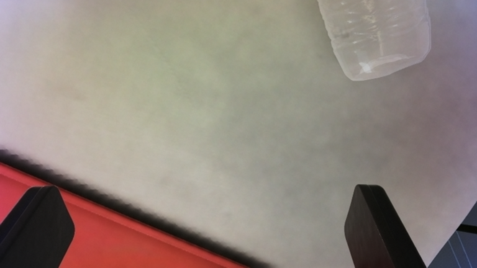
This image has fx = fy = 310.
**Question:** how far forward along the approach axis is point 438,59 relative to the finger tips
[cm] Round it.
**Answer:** approximately 19 centimetres

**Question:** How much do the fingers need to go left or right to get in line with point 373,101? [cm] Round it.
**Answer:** right by 13 centimetres

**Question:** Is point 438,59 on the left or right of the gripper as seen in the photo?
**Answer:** right

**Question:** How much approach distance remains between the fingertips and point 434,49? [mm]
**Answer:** approximately 196 millimetres

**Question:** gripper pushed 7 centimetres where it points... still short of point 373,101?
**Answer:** yes

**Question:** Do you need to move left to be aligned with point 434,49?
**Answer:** no

